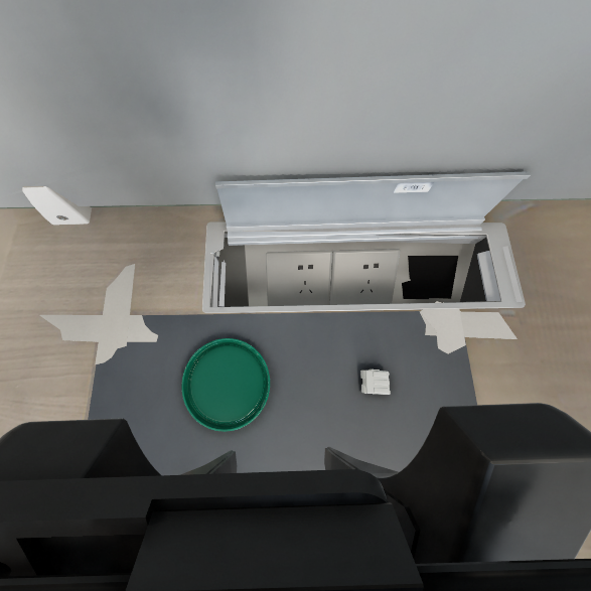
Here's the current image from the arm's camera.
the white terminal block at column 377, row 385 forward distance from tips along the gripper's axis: 5.1 inches
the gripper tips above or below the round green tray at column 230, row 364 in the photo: below
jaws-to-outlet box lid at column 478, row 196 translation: right by 8.7 inches, up by 4.5 inches, forward by 8.5 inches
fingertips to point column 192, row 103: left by 2.4 inches, up by 7.3 inches, forward by 5.6 inches
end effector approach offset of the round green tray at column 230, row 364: 6.0 inches
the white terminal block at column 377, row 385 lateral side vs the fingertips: right
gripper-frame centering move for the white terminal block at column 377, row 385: right by 4.1 inches, down by 2.4 inches
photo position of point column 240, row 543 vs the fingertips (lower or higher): lower
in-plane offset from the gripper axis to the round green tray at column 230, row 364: left by 1.8 inches, down by 2.1 inches
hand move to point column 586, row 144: right by 10.8 inches, up by 6.3 inches, forward by 6.8 inches
